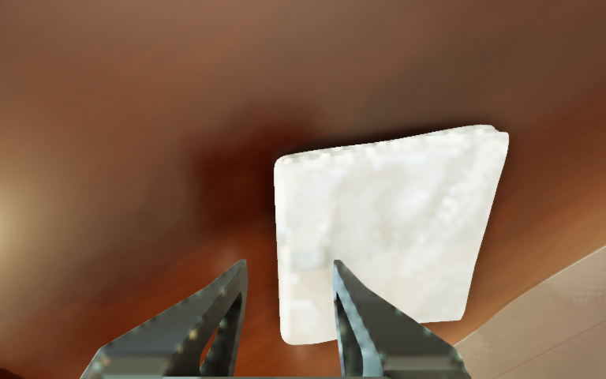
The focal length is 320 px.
**Which of these is closer to the viewer: the point at (x=375, y=143) or the point at (x=274, y=373)? Answer in a sentence.**
In this photo, of the point at (x=375, y=143) and the point at (x=274, y=373), the one closer to the camera is the point at (x=375, y=143).

**Which of these is closer to the viewer: the point at (x=68, y=93) or the point at (x=329, y=347)? Answer in a sentence.**
In this photo, of the point at (x=68, y=93) and the point at (x=329, y=347), the one closer to the camera is the point at (x=68, y=93).

**Which of these is closer to the viewer: the point at (x=91, y=345) or the point at (x=402, y=157)? Answer in a sentence.**
In this photo, of the point at (x=91, y=345) and the point at (x=402, y=157), the one closer to the camera is the point at (x=402, y=157).

**Report the point-to-point distance between the point at (x=329, y=347) and the point at (x=375, y=143). Give it in centimeters. A rough figure will do. Answer in a sentence.**
As the crow flies, the point at (x=329, y=347) to the point at (x=375, y=143) is 13 centimetres.

**distance from camera to the point at (x=469, y=39), in centimeters? A rough figure will do. Answer in a sentence.**
The range from the camera to the point at (x=469, y=39) is 14 centimetres.

**distance the point at (x=274, y=373) and the point at (x=91, y=345)
Give it in centimeters. A rough figure will do. Answer in a sentence.**
Taking depth into account, the point at (x=274, y=373) and the point at (x=91, y=345) are 11 centimetres apart.

**What's the 3D distance the point at (x=469, y=39) to the point at (x=68, y=93), in centimeters? A rough figure will do. Answer in a sentence.**
Going straight from the point at (x=469, y=39) to the point at (x=68, y=93) covers 17 centimetres.

